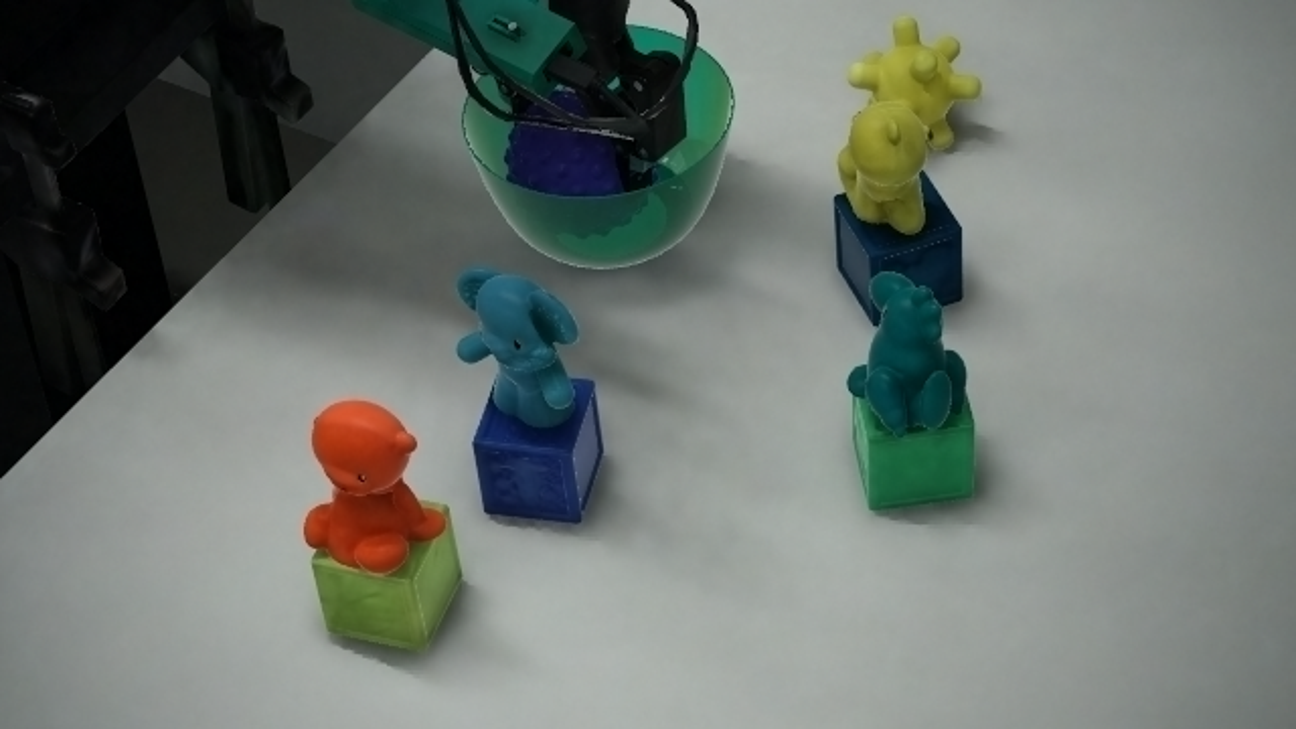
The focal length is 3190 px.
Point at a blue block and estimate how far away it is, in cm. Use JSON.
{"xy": [549, 464], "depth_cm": 163.0}
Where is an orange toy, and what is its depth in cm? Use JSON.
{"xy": [369, 541], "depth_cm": 156.2}
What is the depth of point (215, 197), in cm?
281.8
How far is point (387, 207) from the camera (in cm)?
185.2
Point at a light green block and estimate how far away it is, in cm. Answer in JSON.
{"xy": [420, 598], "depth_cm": 158.4}
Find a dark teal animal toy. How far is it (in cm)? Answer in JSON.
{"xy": [914, 373], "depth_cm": 159.5}
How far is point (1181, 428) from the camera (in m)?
1.67
